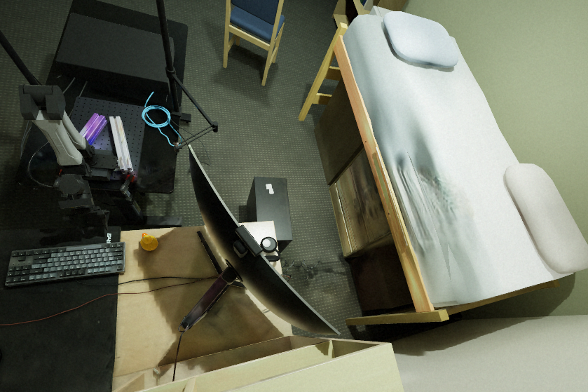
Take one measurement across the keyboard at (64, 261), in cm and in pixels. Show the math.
Physical size ≈ 13.3 cm
Endpoints: (63, 247), (67, 279)
Size in the image = √((67 − 63)² + (279 − 247)²) = 32 px
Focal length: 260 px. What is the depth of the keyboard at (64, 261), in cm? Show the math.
Distance from the camera = focal length × physical size ÷ size in the image = 260 × 13.3 ÷ 32 = 108.1 cm
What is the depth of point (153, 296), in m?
1.10
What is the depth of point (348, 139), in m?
2.16
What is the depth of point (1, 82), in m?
1.90
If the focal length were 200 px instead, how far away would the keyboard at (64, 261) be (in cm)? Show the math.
Distance from the camera = focal length × physical size ÷ size in the image = 200 × 13.3 ÷ 32 = 83.1 cm
